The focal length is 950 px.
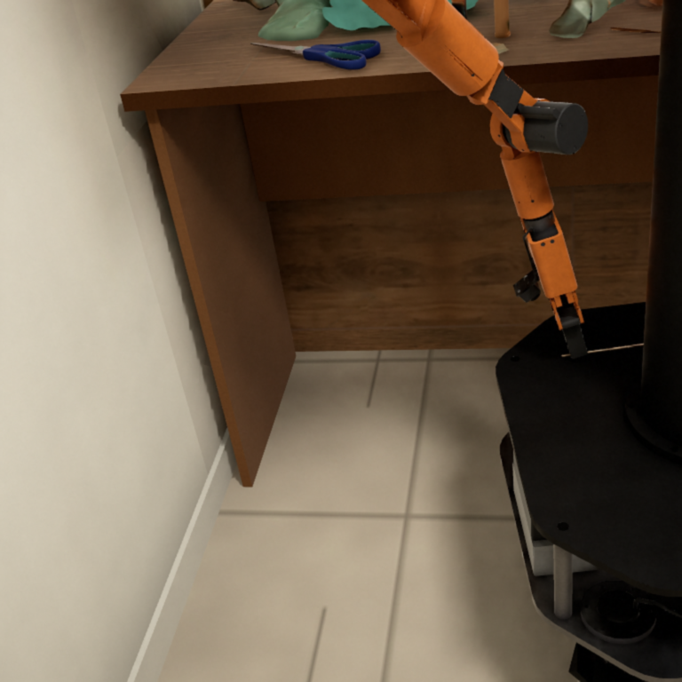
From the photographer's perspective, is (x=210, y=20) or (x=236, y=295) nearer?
(x=210, y=20)

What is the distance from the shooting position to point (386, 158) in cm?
169.7

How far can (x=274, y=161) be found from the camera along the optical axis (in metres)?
1.736

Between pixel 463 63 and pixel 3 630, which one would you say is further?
pixel 3 630

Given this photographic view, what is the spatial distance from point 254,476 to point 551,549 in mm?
735

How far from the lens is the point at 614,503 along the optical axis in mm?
1032

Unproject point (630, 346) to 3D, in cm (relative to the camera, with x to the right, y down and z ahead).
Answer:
(38.0, 0.8, 124.5)

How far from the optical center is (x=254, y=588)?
4.981 feet

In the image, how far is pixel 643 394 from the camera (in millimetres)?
1110

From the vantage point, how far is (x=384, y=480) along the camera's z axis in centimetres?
168.3

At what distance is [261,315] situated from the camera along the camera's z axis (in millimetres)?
1791

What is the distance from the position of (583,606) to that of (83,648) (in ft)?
2.032

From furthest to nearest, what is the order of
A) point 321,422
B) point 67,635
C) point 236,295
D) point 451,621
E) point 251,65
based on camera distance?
1. point 321,422
2. point 236,295
3. point 451,621
4. point 251,65
5. point 67,635

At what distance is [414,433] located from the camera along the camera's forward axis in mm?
1778

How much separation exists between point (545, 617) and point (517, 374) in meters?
0.314

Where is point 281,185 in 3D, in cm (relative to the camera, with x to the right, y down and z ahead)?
(-11.0, -29.0, 176.2)

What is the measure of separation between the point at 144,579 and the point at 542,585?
23.09 inches
